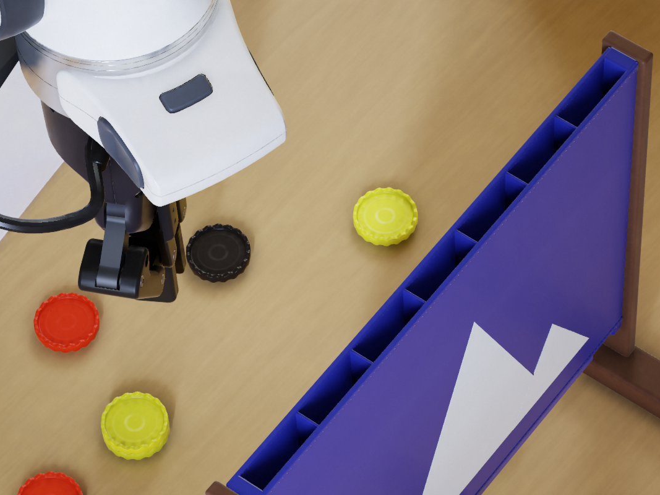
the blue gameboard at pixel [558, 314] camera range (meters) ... 1.36
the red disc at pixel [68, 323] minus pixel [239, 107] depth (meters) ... 0.25
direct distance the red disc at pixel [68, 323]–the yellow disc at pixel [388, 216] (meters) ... 0.17
